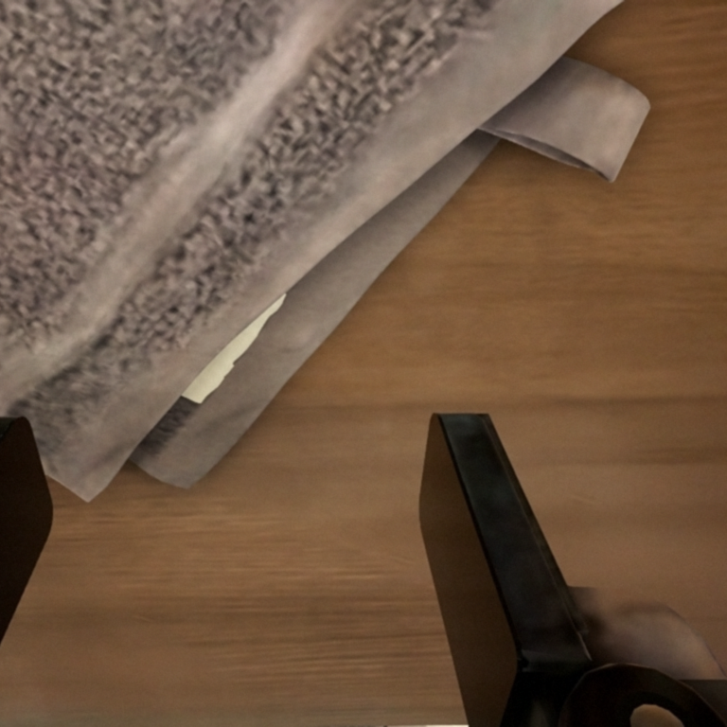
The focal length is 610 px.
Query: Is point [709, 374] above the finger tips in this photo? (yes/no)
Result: Yes.
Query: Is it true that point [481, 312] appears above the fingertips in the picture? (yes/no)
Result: Yes.
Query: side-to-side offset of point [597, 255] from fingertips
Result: Right: 8.3 centimeters.
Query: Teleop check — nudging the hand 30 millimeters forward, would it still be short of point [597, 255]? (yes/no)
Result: Yes.
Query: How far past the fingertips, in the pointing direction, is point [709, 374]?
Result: 6.6 centimeters.
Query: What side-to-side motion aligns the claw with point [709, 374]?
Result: Right: 12.1 centimeters.
